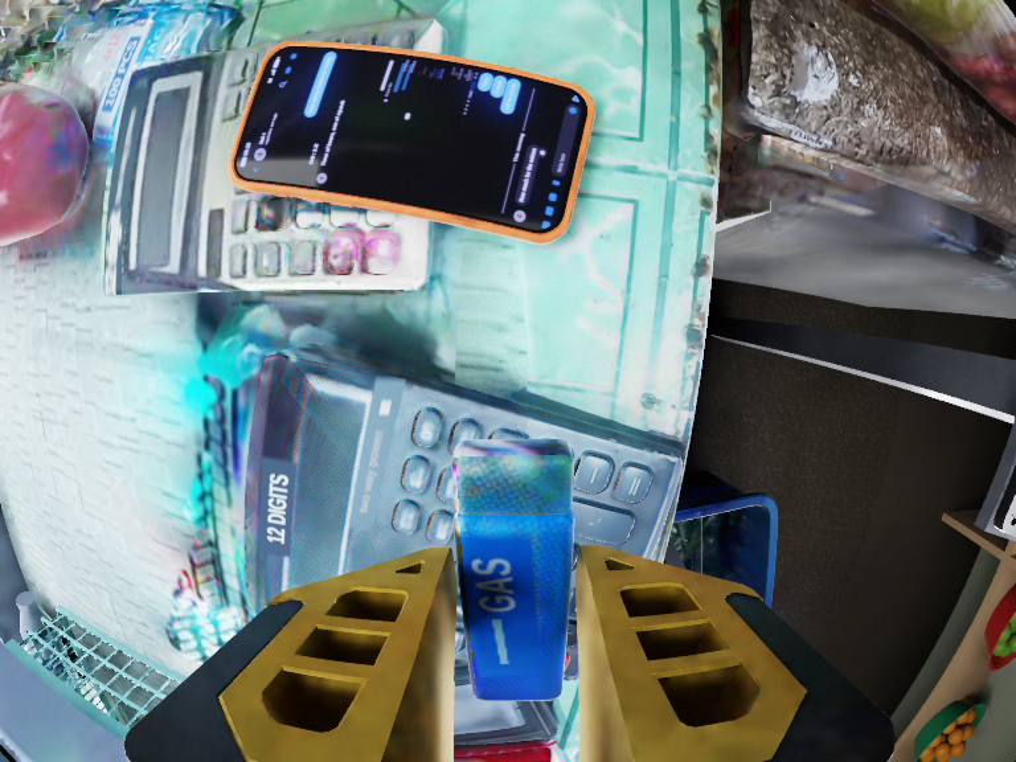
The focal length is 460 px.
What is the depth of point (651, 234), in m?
0.195
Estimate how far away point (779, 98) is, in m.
0.229
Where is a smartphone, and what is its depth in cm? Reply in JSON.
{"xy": [412, 125], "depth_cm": 17.4}
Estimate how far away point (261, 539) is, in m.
0.195
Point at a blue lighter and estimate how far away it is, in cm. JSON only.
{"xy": [520, 569], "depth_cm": 7.9}
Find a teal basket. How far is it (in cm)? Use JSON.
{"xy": [115, 724], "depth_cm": 19.8}
